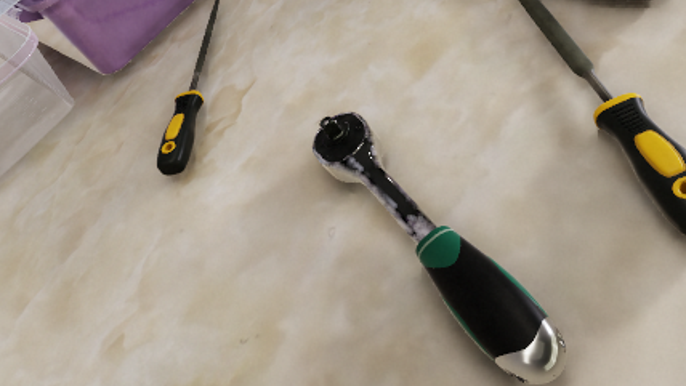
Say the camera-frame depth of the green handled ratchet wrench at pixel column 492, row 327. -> 186mm, roughly.
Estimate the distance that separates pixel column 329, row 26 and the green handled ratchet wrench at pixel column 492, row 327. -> About 226mm, straight-line.
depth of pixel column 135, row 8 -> It's 416mm away.
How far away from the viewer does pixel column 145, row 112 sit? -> About 379mm from the camera.
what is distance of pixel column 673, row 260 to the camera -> Approximately 198mm.
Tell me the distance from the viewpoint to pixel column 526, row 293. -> Around 190mm.
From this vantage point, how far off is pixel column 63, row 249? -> About 325mm.
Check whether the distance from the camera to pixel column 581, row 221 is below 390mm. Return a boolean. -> true
